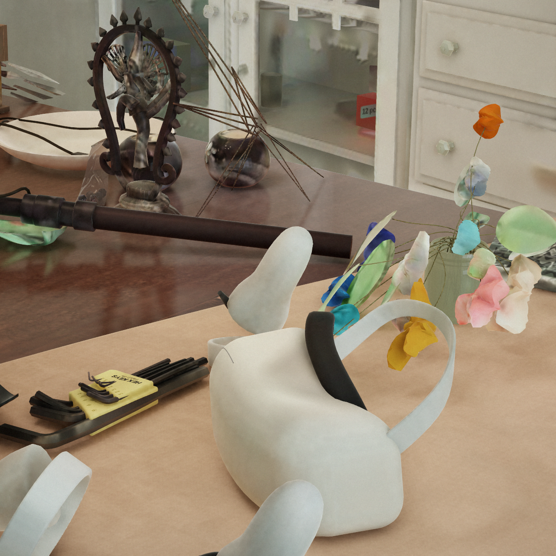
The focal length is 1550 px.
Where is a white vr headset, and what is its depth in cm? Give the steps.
Pixel: (287, 429)
Edge pixels: (215, 438), (444, 406)
Size in pixels = √((444 - 215)² + (438 - 406)²) = 231 px
True size ≈ 16.1 cm
Distance = focal length × true size / size in pixels = 1550 × 16.1 / 231 = 108.0 cm
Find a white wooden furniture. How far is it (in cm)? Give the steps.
Pixel: (523, 57)
Edge pixels: (482, 90), (496, 13)
Size in pixels = √((496 - 482)² + (90 - 13)²) = 78 px
True size ≈ 15.2 cm
Distance = focal length × true size / size in pixels = 1550 × 15.2 / 78 = 302.1 cm
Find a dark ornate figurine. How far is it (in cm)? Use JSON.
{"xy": [127, 76], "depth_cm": 160.7}
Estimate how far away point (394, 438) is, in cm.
100.7
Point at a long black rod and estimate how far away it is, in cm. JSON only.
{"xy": [223, 231], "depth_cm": 154.9}
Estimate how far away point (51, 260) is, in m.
1.547
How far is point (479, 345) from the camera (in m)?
1.329
